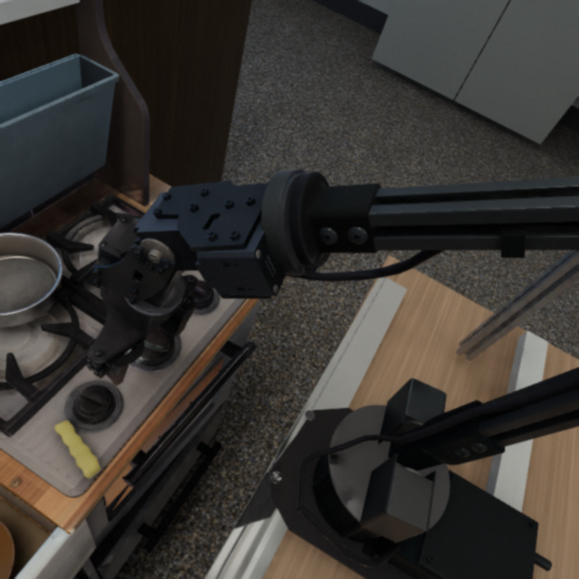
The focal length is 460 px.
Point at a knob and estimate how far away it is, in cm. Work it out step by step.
Location: (88, 408)
Opposite edges: (94, 385), (94, 424)
Size in the image = 424 - 385 = 39 px
Physical size ~ 3.4 cm
Distance from the camera = focal length * physical size / size in the image = 460 * 3.4 / 39 = 40.1 cm
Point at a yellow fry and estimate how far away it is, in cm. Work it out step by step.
Location: (61, 430)
Opposite edges: (59, 423), (95, 473)
Size in the image = sqrt((95 - 59)**2 + (473 - 423)**2) = 62 px
Physical size ~ 5.4 cm
Distance from the camera = focal length * physical size / size in the image = 460 * 5.4 / 62 = 40.1 cm
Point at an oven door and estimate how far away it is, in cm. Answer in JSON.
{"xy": [163, 494], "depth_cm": 76.0}
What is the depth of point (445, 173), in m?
1.859
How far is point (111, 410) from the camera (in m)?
0.415
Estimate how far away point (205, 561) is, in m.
0.836
